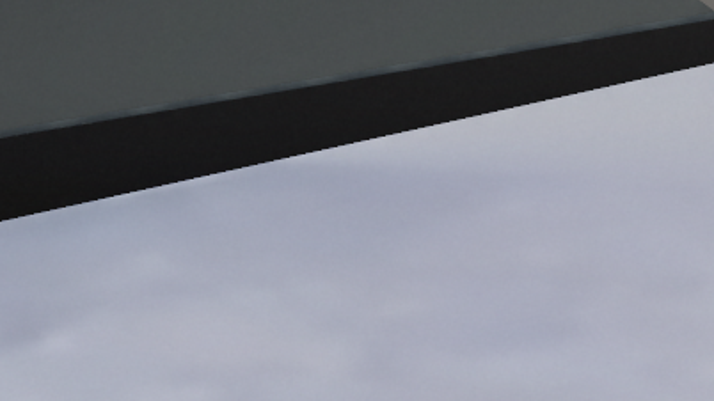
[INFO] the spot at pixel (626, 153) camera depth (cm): 89.5
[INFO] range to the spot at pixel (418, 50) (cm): 99.7
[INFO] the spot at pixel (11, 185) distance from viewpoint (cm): 92.3
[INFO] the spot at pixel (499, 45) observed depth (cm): 100.0
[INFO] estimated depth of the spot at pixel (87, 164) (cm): 93.3
